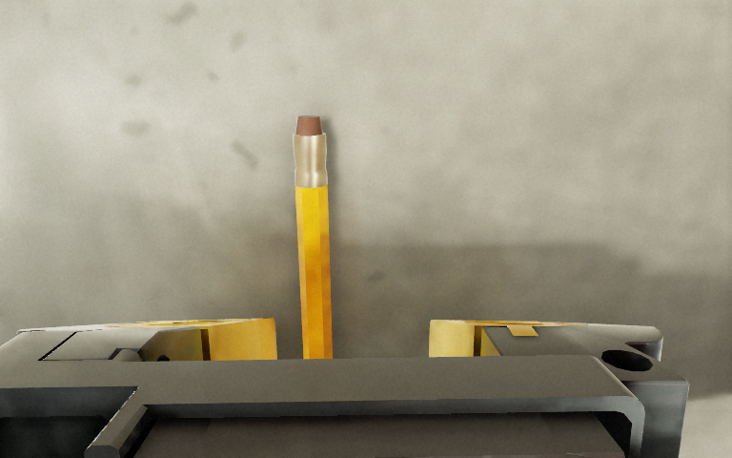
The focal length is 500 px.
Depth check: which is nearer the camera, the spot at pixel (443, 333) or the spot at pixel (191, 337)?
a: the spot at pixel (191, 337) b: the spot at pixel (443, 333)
a
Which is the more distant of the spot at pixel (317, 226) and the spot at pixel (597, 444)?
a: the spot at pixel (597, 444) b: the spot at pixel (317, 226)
b
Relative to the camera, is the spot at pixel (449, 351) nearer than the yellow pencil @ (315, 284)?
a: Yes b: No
a
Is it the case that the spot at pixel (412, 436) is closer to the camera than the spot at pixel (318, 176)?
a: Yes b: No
a
